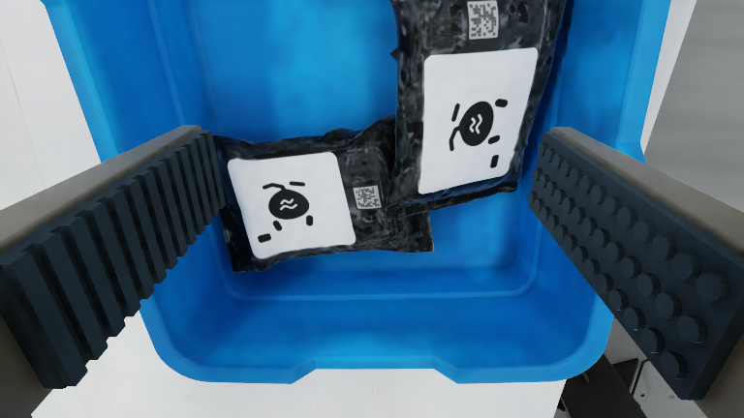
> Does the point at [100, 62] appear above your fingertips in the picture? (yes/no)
Yes.
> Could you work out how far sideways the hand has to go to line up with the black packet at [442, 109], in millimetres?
Right 30 millimetres.
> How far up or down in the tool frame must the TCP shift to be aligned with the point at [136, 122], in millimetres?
Down 12 millimetres.
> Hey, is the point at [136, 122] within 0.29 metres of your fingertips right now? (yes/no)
Yes.
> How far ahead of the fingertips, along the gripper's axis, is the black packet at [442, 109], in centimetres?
7.8 centimetres.
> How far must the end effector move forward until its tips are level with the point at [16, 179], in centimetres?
13.8 centimetres.
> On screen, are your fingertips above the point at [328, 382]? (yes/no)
Yes.
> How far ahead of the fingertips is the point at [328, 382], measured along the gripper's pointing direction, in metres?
0.120 metres.
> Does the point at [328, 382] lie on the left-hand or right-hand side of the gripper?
Left.
